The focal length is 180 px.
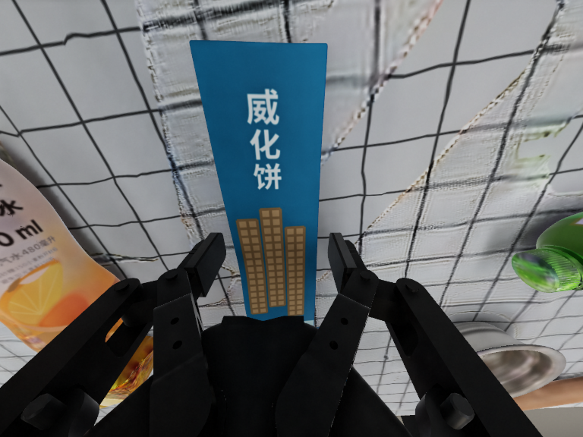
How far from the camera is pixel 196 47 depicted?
0.066 meters

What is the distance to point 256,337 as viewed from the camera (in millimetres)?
62

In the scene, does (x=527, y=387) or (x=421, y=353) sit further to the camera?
(x=527, y=387)

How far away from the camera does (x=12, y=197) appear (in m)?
0.117

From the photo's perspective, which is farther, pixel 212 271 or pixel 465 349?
pixel 212 271

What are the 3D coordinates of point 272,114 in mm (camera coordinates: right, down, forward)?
(-8, -45, 77)

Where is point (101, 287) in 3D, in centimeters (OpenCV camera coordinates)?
(-16.3, 5.9, 15.4)

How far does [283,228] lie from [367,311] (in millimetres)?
57

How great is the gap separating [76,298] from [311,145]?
0.208 meters

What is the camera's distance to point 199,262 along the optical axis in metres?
0.096

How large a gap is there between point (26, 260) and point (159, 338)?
0.151 meters

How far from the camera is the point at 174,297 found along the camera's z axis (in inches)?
2.96

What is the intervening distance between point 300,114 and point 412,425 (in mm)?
790

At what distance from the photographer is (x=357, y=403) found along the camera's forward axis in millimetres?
47

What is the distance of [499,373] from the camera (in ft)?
0.745

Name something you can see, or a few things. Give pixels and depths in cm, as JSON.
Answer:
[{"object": "green drink bottle", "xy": [556, 236], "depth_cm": 14.0}, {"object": "blue cookie box", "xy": [269, 202], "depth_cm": 9.5}]

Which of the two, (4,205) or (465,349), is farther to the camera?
(4,205)

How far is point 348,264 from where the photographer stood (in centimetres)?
9.4
